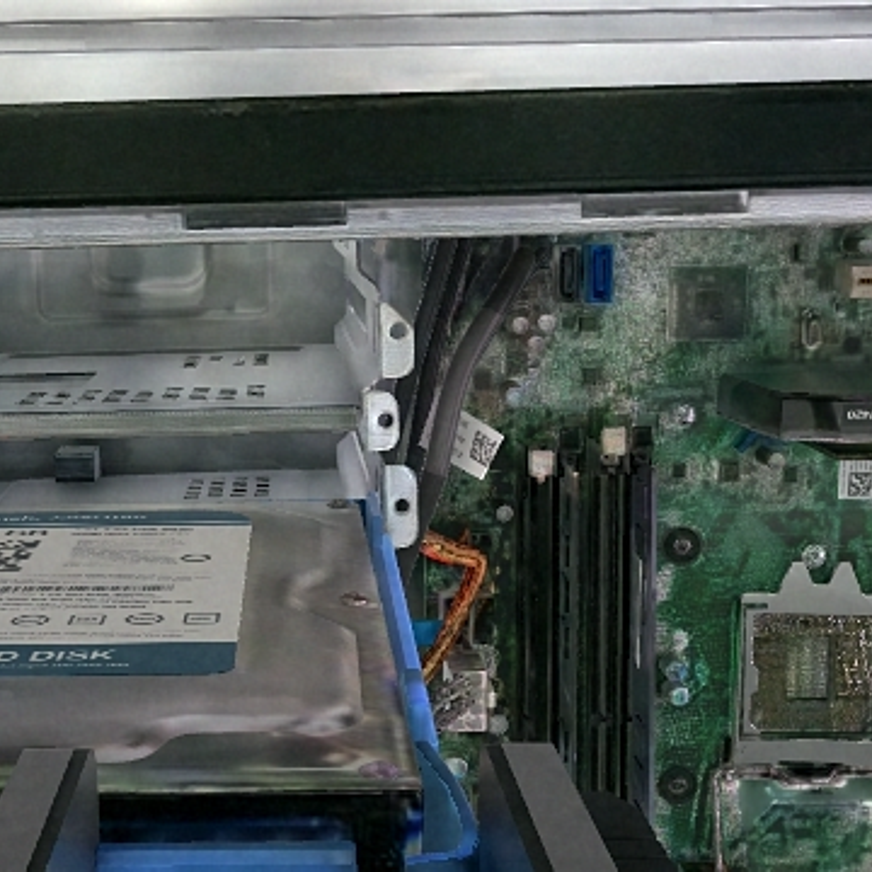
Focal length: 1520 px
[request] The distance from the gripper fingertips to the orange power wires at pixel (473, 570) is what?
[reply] 295 mm.
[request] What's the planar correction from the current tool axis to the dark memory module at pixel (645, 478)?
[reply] Right by 102 mm / down by 15 mm.
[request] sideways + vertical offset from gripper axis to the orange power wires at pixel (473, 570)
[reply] Right by 54 mm / down by 42 mm.
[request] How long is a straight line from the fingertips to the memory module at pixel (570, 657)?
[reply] 299 mm.
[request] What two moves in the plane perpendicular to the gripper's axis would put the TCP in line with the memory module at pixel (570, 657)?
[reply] Right by 81 mm / down by 66 mm.
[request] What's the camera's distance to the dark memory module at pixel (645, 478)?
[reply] 432 mm.
